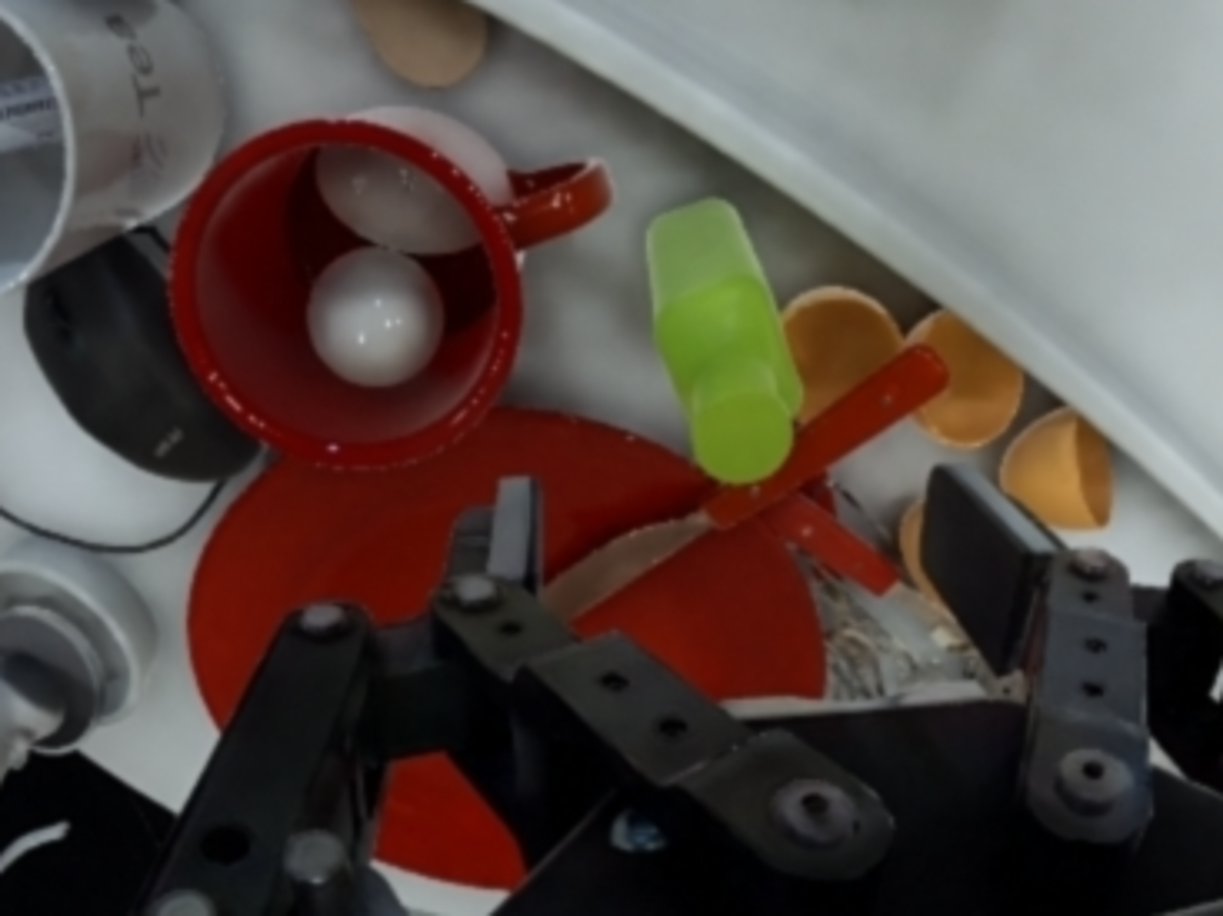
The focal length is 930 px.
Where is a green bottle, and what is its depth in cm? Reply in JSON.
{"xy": [761, 384], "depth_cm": 19.2}
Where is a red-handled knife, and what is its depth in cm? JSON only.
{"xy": [888, 381], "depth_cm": 26.1}
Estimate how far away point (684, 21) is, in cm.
25.3
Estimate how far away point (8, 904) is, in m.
0.675
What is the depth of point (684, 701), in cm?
8.6
